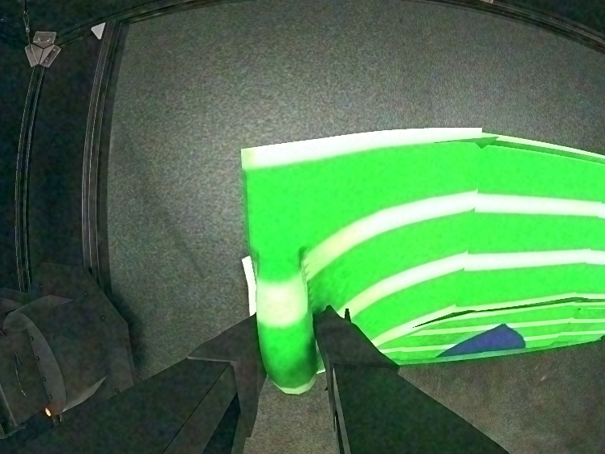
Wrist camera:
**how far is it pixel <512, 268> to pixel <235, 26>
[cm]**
35.5

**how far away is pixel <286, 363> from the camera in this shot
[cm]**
6.5

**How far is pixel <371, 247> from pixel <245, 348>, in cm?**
5.2

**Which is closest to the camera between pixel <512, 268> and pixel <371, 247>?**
pixel <371, 247>

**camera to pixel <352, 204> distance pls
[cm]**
8.8

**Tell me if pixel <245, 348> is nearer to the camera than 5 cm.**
no

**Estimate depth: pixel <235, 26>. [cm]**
30.5

